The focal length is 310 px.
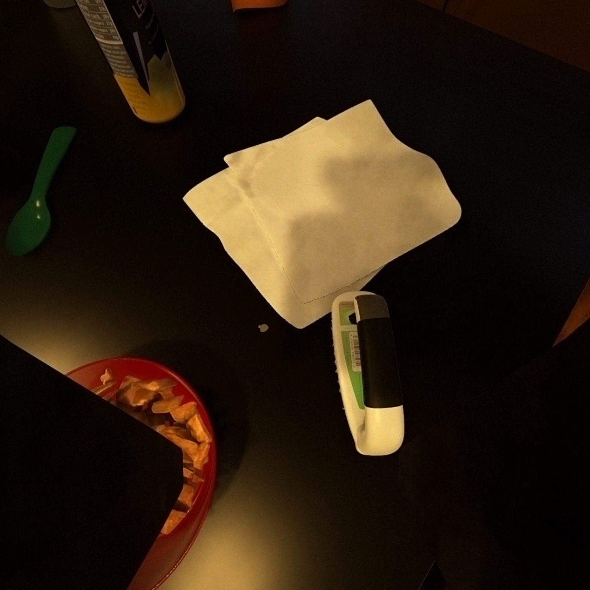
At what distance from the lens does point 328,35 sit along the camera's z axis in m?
0.379

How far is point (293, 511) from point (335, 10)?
21.76 inches

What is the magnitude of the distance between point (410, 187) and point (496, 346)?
0.500 feet

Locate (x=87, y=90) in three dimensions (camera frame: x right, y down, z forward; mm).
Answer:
(-232, -228, 342)

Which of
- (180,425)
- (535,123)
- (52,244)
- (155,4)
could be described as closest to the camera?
(180,425)

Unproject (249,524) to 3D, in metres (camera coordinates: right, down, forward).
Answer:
(-0.028, 0.143, 0.190)

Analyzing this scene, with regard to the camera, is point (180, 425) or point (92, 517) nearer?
point (92, 517)

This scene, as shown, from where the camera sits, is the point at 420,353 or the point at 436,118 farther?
the point at 436,118

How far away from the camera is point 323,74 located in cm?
35.1

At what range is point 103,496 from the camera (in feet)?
0.174

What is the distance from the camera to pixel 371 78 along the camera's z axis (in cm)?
34.8

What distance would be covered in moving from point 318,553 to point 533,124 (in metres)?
0.431

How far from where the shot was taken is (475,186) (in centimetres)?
28.9

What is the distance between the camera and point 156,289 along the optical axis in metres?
0.251

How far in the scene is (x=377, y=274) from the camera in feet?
0.836

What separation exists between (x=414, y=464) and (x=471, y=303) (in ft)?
0.676

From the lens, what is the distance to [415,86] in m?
0.343
